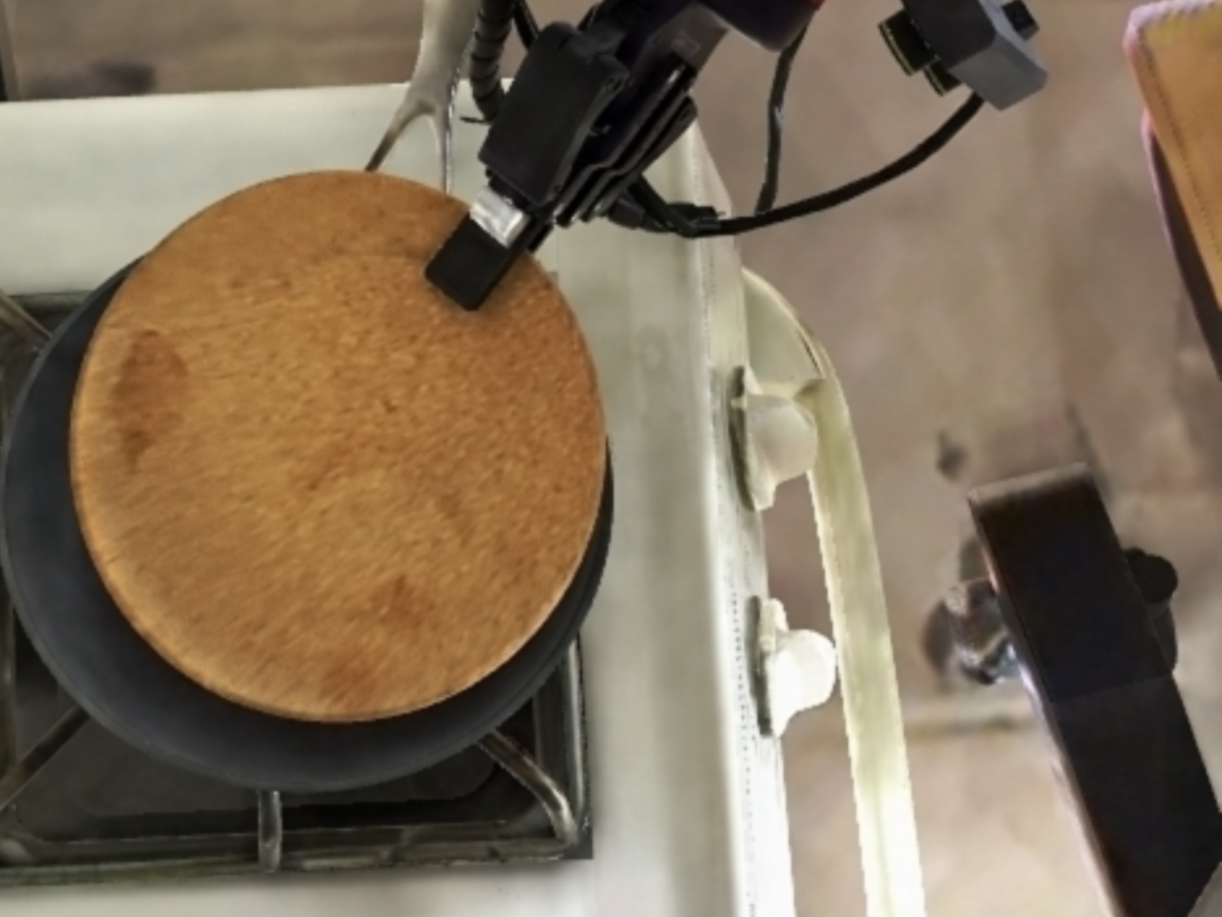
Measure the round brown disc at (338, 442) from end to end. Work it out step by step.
Actual size ≈ 18.2 cm
Opposite edges: (338, 169), (338, 721)
Apparent size = 721 - 169 = 552 px
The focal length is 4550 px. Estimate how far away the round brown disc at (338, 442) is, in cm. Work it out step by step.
Distance = focal length × actual size / apparent size = 4550 × 18.2 / 552 = 150.0 cm
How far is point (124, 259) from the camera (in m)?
1.639
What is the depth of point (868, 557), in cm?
172.3
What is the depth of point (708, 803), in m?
1.549
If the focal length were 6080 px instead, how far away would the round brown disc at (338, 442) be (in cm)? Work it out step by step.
Distance = focal length × actual size / apparent size = 6080 × 18.2 / 552 = 200.5 cm
